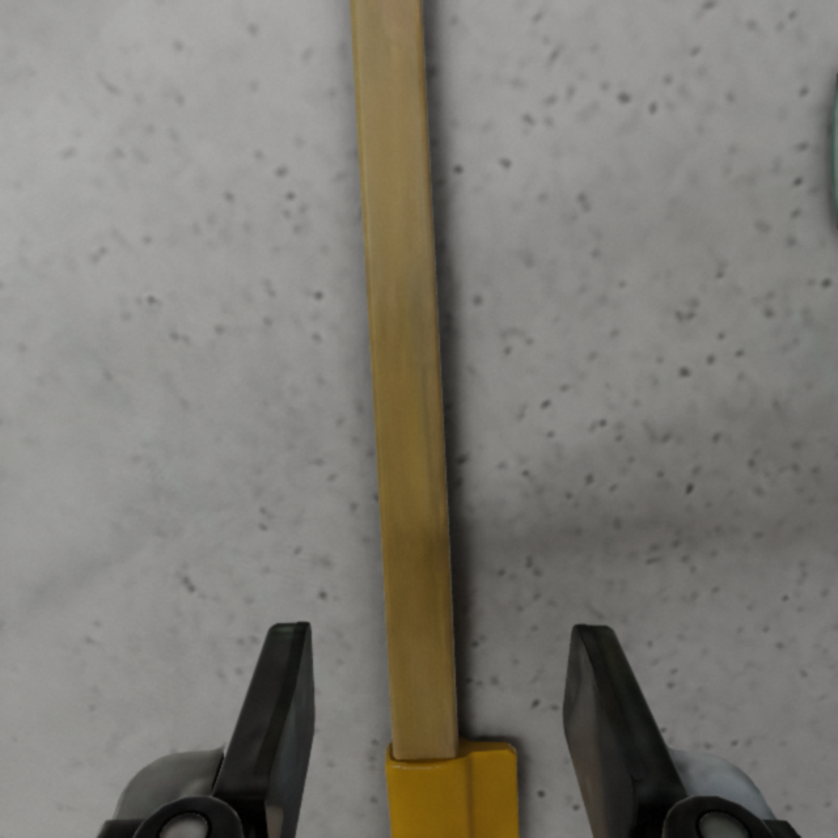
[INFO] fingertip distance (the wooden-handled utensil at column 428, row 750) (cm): 7.3
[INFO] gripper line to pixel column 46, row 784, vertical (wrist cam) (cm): down: 7.8
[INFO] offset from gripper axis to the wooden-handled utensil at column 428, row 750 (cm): left: 0.1; down: 6.0
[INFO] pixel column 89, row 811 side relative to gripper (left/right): left
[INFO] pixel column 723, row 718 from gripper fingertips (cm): 10.8
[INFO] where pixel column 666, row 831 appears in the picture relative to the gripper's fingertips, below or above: below
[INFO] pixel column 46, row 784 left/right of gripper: left
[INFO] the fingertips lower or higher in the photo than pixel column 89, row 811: higher
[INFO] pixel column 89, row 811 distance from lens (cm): 19.7
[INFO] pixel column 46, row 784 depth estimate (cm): 19.4
